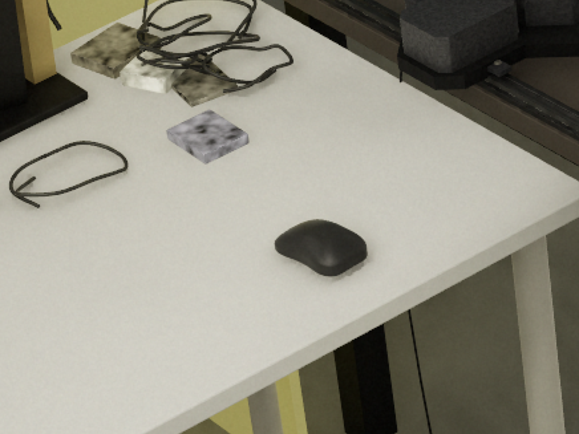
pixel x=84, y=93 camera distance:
3.9 metres
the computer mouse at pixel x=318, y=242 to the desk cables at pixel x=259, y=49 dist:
0.4 metres
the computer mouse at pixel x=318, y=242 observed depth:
3.5 metres
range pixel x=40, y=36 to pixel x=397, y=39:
0.4 metres
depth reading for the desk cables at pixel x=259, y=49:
3.9 metres
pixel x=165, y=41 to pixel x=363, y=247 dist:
0.5 metres
